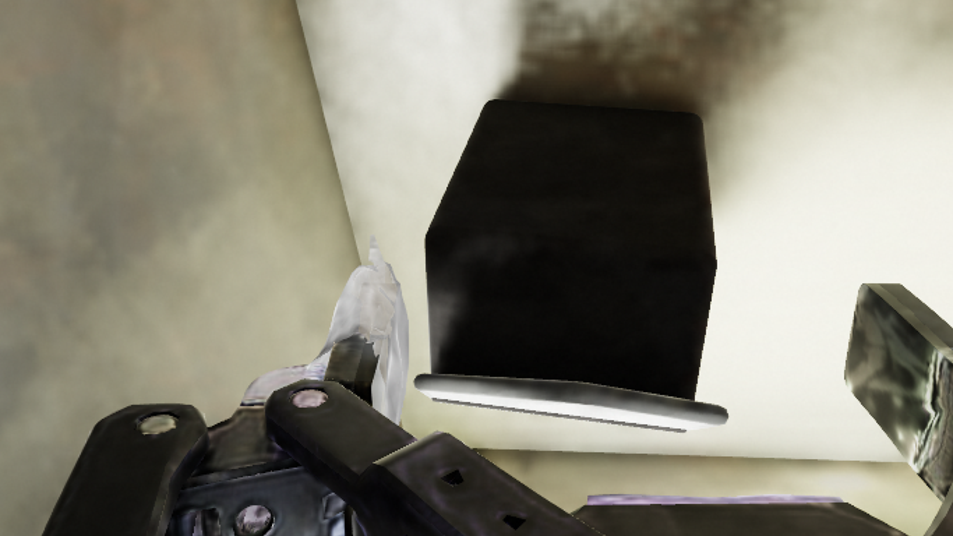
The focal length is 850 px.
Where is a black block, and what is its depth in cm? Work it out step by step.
Pixel: (554, 313)
Opposite edges: (424, 252), (715, 274)
Span in pixels = √((715 − 424)² + (274 − 252)²) = 292 px
Physical span ≈ 6.0 cm
Distance = focal length × physical span / span in pixels = 850 × 6.0 / 292 = 17.5 cm
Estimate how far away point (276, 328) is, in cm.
22.2
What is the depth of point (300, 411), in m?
0.111
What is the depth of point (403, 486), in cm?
9.1
